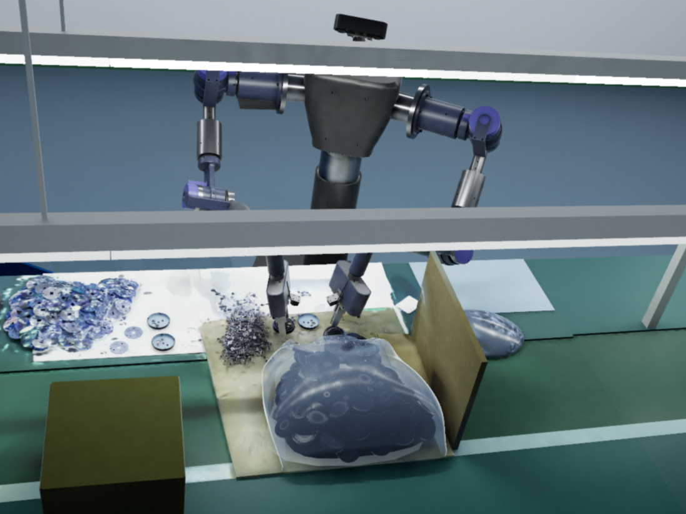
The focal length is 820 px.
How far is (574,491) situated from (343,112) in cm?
128.6

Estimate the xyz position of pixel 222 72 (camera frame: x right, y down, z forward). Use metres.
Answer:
(-0.363, -0.555, 2.467)

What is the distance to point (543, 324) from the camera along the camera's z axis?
8.652ft

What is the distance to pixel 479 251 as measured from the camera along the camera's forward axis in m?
4.239

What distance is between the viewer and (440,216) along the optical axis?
143.5cm

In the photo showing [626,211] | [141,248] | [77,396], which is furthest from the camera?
[77,396]

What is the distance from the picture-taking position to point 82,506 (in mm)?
1703

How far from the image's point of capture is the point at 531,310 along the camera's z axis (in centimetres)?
268.3

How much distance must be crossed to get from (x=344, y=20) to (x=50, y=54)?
895 mm

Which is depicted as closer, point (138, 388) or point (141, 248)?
point (141, 248)

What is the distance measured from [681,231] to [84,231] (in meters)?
1.107

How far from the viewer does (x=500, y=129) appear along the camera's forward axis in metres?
2.474

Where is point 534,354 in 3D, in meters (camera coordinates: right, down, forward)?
(0.596, 0.305, 2.526)

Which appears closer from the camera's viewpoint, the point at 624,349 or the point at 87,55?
the point at 87,55

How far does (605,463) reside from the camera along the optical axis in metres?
2.201

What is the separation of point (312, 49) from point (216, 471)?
3.458 ft

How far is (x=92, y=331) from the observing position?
2.324 metres
